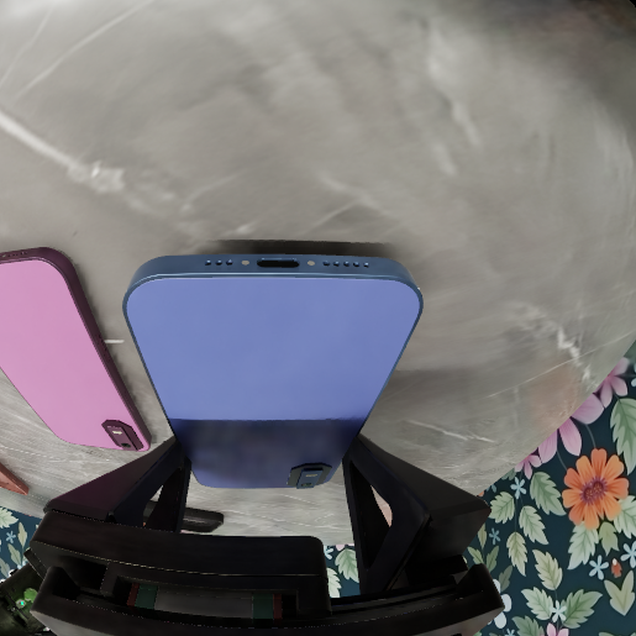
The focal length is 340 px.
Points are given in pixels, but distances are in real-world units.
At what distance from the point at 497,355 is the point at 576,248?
70 mm

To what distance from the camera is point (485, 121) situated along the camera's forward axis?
0.086 meters

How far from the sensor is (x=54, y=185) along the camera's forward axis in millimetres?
79

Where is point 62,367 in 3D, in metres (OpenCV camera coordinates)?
(-0.117, 0.023, 0.123)

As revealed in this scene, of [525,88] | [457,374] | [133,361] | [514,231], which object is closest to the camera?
[525,88]

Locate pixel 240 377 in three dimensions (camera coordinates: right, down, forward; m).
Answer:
(-0.021, 0.016, 0.091)

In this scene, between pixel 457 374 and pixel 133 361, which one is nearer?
pixel 133 361

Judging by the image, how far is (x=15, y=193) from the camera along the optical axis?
7.6 cm

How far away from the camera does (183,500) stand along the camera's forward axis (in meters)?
0.116

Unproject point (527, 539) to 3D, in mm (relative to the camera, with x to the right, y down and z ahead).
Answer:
(315, 303, 349)

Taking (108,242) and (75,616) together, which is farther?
(108,242)

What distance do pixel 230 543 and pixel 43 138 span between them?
12.2 centimetres

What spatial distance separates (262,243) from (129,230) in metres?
0.045

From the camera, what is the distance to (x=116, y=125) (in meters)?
0.073

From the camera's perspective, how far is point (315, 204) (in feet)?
0.330

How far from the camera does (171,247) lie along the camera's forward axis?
103mm

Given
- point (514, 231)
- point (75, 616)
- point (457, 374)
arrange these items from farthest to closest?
point (457, 374) > point (514, 231) > point (75, 616)

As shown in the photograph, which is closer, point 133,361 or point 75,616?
point 75,616

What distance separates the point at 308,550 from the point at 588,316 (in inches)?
7.66

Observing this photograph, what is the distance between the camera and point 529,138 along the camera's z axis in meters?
0.089

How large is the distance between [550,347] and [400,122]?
159mm

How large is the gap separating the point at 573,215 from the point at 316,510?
33.9 cm

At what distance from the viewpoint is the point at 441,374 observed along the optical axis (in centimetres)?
17.0
